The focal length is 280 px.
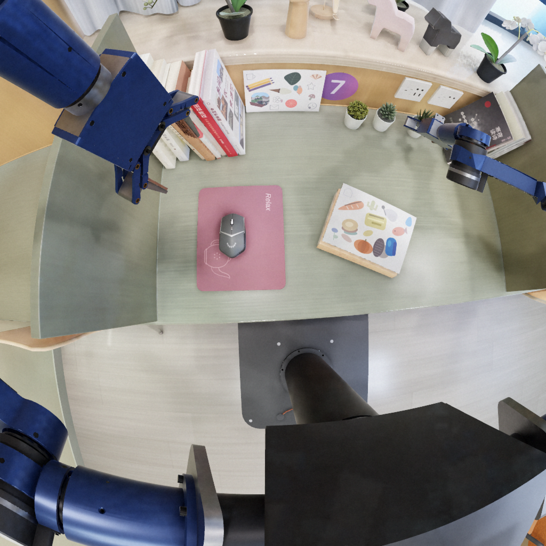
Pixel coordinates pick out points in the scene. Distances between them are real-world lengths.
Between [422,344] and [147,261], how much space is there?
142.6 centimetres

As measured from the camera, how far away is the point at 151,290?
1.997 ft

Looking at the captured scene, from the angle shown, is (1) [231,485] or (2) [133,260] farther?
(1) [231,485]

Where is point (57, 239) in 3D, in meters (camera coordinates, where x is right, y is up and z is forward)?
(-0.283, 0.044, 0.286)

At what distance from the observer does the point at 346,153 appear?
69.0 cm

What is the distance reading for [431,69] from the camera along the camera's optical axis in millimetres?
511

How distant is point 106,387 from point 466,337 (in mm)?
2145

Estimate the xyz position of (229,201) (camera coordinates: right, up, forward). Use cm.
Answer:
(-10.8, 17.7, 66.4)

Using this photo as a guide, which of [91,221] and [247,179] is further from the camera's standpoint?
[247,179]

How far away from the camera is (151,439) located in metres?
1.269

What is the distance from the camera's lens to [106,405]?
1280mm

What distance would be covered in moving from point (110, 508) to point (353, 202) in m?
0.690

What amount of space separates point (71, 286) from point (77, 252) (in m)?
0.051

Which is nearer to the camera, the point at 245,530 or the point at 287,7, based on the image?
the point at 245,530

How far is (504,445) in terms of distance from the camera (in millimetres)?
188

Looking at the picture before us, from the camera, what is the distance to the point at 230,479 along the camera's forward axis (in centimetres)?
125.8

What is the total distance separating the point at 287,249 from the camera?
65.9cm
